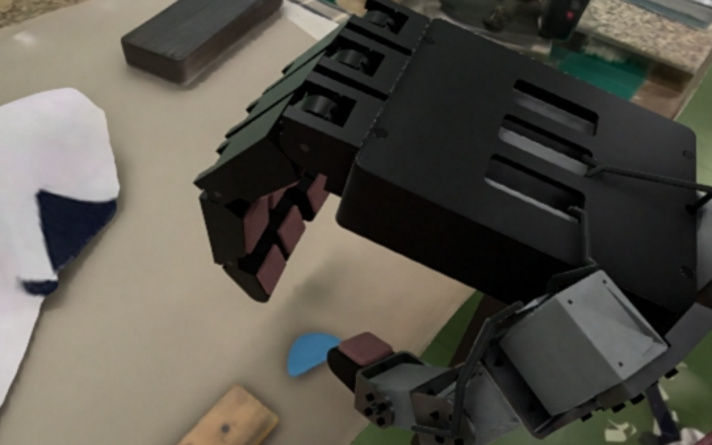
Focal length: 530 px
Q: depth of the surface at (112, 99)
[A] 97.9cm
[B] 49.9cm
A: [B]
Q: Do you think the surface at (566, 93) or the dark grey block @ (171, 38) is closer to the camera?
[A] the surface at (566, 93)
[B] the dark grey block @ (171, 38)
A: [A]
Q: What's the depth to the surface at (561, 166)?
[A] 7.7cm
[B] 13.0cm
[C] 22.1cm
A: [C]
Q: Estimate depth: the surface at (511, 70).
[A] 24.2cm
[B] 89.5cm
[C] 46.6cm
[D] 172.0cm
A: [A]
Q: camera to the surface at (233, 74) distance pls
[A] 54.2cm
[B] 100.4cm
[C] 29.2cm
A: [A]
